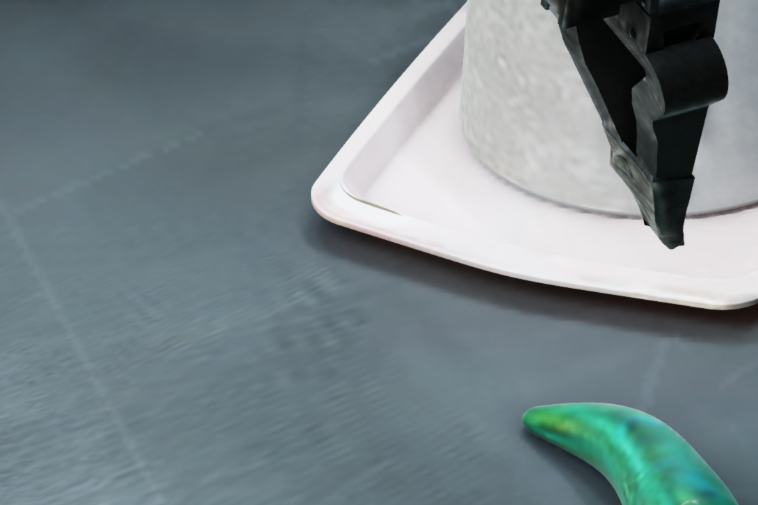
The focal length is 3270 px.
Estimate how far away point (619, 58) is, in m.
0.812
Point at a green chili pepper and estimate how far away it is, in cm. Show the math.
Location: (642, 449)
Endpoints: (619, 499), (684, 439)
Size in the image = sqrt((684 - 619)^2 + (499 - 439)^2) = 88 px
Physical size: about 2.4 cm
Distance = focal length * physical size / size in the image = 3270 * 2.4 / 88 = 89.2 cm
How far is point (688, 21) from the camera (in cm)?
77.1
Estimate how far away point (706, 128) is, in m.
0.983
